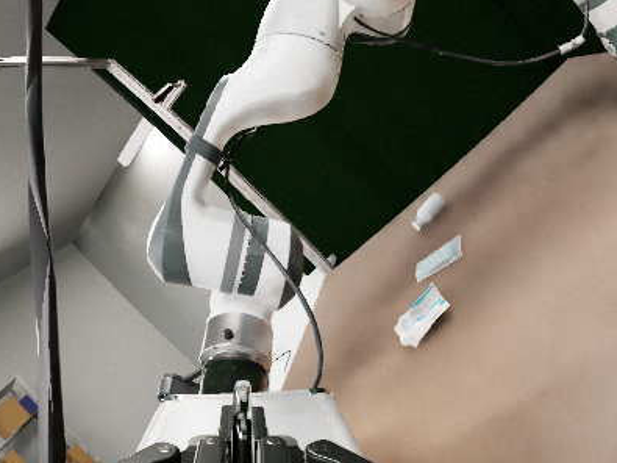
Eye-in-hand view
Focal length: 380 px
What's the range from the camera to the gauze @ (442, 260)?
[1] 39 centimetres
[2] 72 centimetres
[2] 72 centimetres
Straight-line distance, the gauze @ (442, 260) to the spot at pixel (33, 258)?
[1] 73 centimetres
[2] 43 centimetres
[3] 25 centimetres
[1] 73 centimetres
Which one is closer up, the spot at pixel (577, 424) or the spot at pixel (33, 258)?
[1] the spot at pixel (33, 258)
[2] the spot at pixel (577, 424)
[1] the spot at pixel (33, 258)
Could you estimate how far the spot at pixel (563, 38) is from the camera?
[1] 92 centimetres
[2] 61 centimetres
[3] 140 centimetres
[1] 92 centimetres
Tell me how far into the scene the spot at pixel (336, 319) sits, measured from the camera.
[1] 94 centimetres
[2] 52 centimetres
[1] 94 centimetres
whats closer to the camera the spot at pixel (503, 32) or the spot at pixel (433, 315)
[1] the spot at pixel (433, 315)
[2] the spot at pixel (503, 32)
[1] the spot at pixel (433, 315)
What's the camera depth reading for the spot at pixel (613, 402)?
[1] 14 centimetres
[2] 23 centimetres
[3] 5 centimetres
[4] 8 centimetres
[2] 23 centimetres
